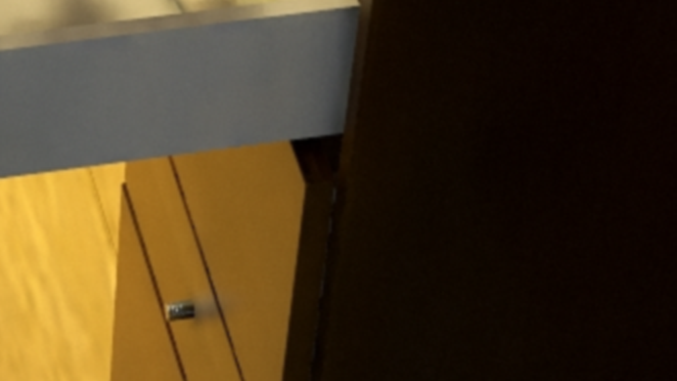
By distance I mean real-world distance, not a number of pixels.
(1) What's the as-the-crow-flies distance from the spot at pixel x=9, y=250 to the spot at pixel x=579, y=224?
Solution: 4.2 ft
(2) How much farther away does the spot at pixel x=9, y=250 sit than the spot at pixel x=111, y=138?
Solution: 4.3 ft
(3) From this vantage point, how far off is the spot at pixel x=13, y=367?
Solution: 9.5 ft
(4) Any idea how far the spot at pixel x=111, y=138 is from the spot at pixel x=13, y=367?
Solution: 4.1 ft
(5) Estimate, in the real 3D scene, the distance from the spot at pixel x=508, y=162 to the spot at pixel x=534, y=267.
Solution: 0.3 ft
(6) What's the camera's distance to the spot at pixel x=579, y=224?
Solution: 5.8 ft
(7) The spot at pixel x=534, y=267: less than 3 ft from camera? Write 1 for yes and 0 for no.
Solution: 0
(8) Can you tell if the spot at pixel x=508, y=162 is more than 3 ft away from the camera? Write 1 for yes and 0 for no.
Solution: 1
